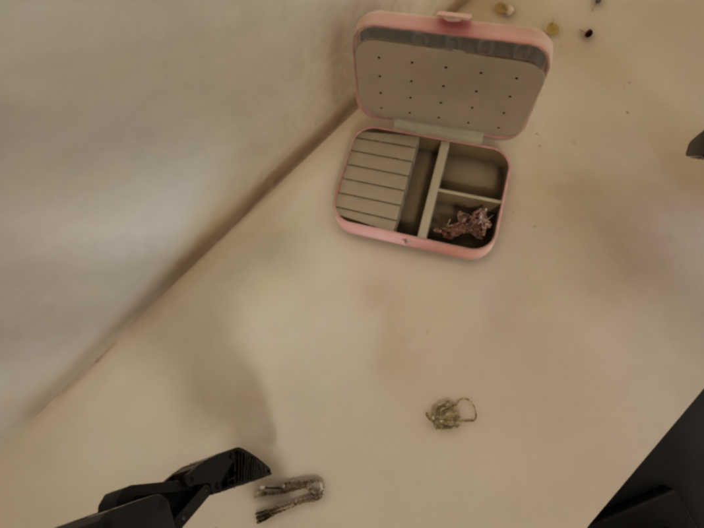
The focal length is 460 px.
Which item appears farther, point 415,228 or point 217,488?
point 415,228

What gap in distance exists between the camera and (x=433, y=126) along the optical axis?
1.479ft

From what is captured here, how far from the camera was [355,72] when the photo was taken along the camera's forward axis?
1.355 feet

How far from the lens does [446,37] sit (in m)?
0.38

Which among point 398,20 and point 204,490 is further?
point 398,20

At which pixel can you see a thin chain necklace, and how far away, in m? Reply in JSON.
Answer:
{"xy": [447, 408], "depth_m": 0.412}

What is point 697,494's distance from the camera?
75.7 cm

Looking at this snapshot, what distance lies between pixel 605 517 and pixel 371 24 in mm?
805

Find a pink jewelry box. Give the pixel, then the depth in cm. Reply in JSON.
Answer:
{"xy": [500, 74], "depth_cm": 36.6}

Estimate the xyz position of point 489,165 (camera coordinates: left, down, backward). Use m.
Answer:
(-0.141, -0.100, -0.468)

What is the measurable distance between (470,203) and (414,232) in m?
0.06

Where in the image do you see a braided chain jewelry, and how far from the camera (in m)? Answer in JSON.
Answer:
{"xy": [307, 482], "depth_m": 0.407}

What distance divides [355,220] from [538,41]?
21.0cm

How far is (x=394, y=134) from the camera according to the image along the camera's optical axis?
464 mm

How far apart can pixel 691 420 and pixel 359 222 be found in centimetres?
73.3

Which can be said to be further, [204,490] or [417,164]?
[417,164]

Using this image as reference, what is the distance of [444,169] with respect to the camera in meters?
0.47

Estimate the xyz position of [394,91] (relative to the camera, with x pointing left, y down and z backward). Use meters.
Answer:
(-0.039, -0.158, -0.420)

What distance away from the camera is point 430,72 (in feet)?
1.26

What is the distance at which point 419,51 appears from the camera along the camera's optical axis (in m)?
0.36
